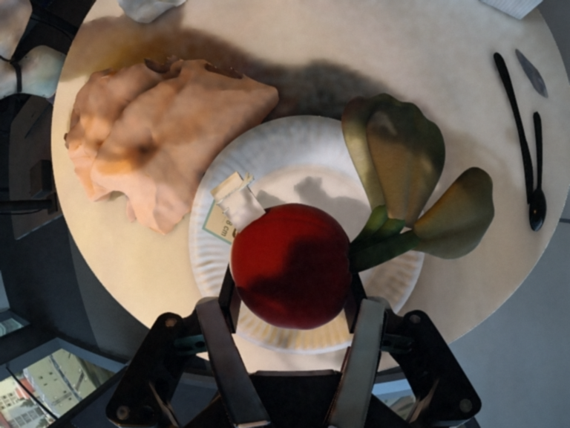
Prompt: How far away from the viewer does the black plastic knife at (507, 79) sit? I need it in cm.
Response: 18 centimetres

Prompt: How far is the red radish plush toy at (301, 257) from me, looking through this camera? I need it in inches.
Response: 4 inches

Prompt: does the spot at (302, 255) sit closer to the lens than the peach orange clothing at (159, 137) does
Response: yes

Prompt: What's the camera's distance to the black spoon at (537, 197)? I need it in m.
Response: 0.18 metres

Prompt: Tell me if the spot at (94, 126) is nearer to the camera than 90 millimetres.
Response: no

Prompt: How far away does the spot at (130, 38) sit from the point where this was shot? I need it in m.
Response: 0.26 metres

